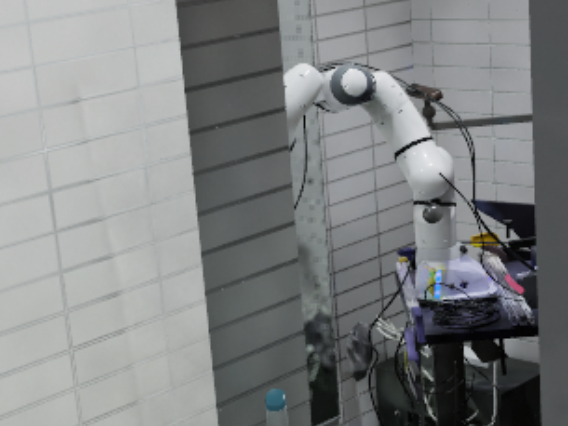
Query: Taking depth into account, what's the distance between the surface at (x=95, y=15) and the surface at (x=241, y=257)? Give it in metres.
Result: 0.52 m
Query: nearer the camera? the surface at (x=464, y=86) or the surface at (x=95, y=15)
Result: the surface at (x=95, y=15)
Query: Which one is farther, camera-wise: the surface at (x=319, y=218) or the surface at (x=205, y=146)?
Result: the surface at (x=319, y=218)
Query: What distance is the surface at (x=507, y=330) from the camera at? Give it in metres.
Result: 3.42 m
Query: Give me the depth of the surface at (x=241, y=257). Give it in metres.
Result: 2.57 m
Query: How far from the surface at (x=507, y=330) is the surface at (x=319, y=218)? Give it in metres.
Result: 1.04 m
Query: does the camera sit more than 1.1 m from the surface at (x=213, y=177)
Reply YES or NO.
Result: YES
